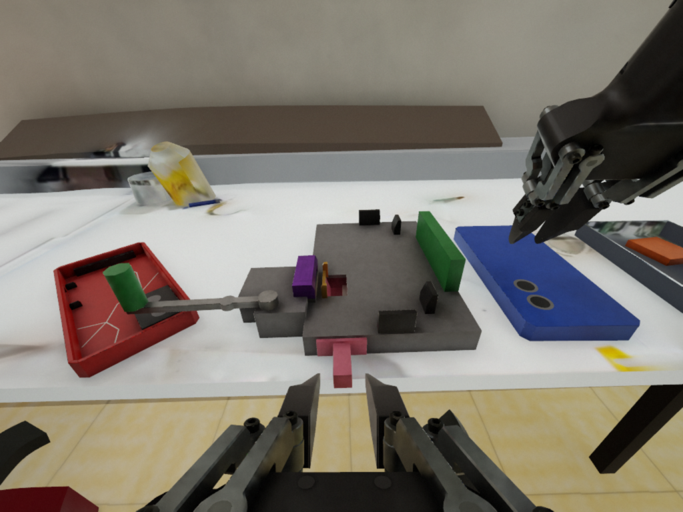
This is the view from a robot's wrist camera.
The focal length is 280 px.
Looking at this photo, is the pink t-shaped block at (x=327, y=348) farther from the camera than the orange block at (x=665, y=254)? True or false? False.
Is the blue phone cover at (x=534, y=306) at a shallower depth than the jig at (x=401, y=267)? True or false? True.
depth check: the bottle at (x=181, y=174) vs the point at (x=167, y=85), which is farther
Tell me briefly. That would be the point at (x=167, y=85).
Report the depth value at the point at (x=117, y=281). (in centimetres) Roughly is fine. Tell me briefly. 19 centimetres.
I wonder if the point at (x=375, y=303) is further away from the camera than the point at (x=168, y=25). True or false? False.
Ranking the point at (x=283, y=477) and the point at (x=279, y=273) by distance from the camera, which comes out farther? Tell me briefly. It would be the point at (x=279, y=273).
